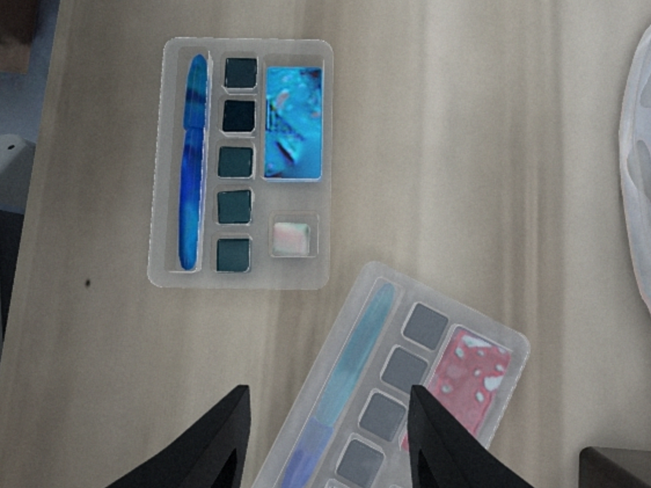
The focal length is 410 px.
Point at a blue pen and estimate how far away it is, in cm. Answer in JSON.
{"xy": [190, 227], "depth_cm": 23.7}
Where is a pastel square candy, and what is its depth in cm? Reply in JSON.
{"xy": [284, 244], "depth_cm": 23.9}
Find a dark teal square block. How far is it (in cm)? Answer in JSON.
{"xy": [231, 208], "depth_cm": 24.1}
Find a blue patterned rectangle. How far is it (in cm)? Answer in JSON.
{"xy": [301, 115], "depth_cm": 25.1}
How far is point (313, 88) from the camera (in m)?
0.25
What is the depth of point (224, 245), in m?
0.24
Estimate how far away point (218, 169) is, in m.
0.24
